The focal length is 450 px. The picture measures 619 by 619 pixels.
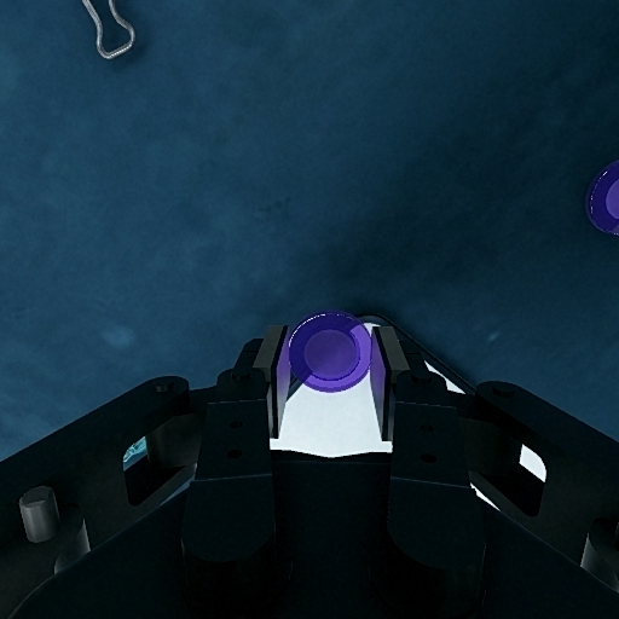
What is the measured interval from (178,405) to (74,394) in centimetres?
15.5

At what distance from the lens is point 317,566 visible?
0.204 feet

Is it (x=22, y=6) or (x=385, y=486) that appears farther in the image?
(x=22, y=6)

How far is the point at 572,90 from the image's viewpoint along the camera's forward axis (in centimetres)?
17.5

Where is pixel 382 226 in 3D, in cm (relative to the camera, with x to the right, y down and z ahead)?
(3.1, -3.6, 19.5)

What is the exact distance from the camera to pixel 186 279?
0.21 m

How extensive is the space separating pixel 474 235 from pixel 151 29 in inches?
6.08

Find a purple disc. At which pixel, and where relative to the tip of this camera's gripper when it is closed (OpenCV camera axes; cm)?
(328, 335), offset (-0.1, -0.8, 0.0)

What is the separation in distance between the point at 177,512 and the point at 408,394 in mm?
57

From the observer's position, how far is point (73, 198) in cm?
20.1

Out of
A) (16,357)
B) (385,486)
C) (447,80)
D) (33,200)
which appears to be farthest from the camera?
(16,357)

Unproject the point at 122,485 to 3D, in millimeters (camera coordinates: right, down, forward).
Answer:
(-39, 36, 94)

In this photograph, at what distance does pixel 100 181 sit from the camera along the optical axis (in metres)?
0.20

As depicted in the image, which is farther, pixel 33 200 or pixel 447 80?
pixel 33 200

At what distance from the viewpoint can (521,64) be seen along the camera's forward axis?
17.3 centimetres

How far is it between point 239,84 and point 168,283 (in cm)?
9.1

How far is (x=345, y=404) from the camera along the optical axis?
216mm

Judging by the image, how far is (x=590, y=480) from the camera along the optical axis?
0.08m
